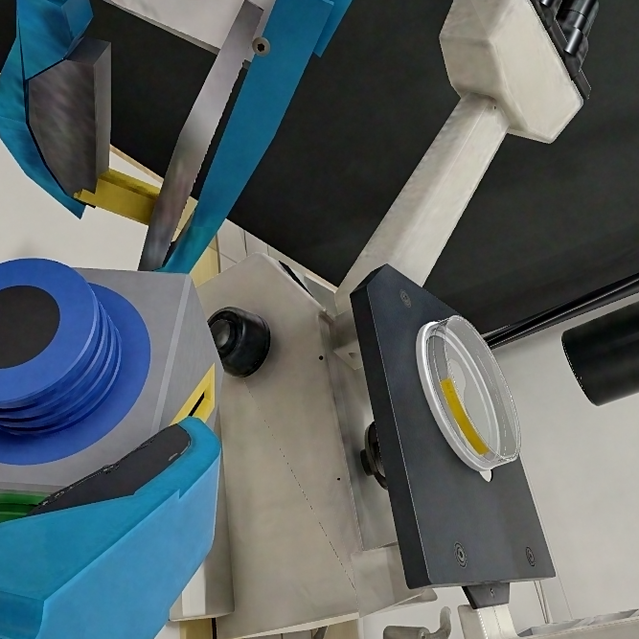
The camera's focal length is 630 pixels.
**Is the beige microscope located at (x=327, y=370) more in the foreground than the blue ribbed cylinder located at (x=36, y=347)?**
no

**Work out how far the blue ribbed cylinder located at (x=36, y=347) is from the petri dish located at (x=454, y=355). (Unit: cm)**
approximately 25.4 cm

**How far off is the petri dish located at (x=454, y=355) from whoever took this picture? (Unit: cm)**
approximately 36.3 cm

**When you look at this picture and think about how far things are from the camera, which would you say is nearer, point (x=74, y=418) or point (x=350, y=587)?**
point (x=74, y=418)

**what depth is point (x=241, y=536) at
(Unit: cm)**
approximately 40.7 cm

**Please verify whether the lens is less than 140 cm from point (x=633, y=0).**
yes

